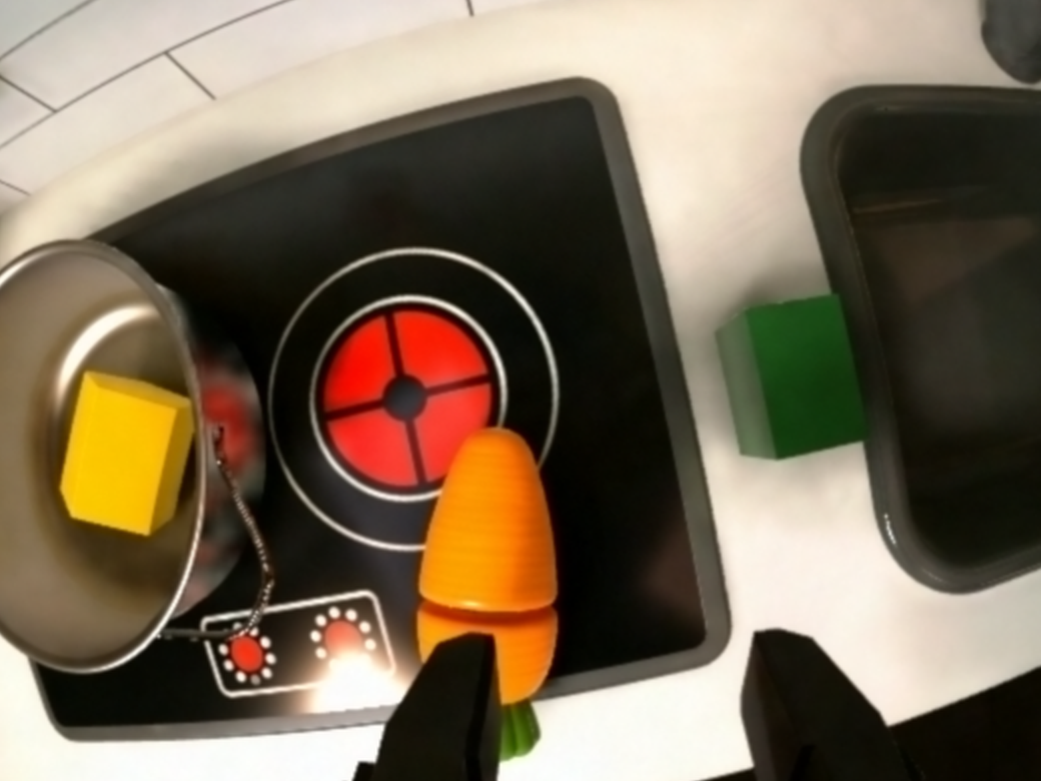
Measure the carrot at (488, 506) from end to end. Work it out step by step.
Actual size: about 4.6 cm
Edges: (488, 427), (488, 610)
Size in the image = 610 - 427 = 183 px
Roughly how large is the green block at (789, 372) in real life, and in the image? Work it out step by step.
Actual size: about 3.8 cm
Edges: (774, 304), (807, 455)
Size in the image = sqrt((807 - 774)^2 + (455 - 304)^2) = 155 px
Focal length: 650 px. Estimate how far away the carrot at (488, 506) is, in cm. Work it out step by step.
Depth = focal length * actual size / size in the image = 650 * 4.6 / 183 = 16.3 cm
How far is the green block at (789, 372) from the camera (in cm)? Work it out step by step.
Depth = focal length * actual size / size in the image = 650 * 3.8 / 155 = 15.9 cm
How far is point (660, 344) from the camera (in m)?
0.186
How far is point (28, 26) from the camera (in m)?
0.106
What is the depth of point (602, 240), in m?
0.183
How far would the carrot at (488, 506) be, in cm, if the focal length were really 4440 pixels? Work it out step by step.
Depth = focal length * actual size / size in the image = 4440 * 4.6 / 183 = 111.6 cm
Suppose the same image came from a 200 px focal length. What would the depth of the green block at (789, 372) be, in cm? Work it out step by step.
Depth = focal length * actual size / size in the image = 200 * 3.8 / 155 = 4.9 cm
